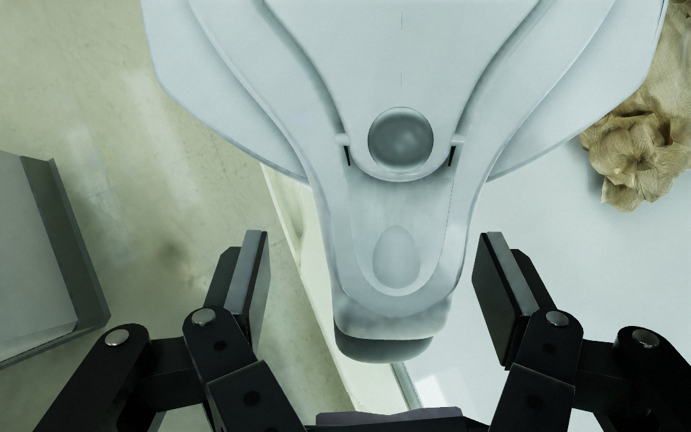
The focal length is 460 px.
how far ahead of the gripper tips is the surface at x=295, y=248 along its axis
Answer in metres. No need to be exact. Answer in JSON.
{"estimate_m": 0.19}

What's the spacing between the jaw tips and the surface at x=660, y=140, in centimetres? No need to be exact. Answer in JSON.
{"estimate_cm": 26}

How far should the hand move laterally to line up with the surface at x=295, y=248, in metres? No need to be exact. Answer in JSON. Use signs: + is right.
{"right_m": -0.05}

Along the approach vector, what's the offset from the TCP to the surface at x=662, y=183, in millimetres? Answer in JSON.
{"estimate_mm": 147}

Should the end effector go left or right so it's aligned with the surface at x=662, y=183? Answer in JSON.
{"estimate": "right"}

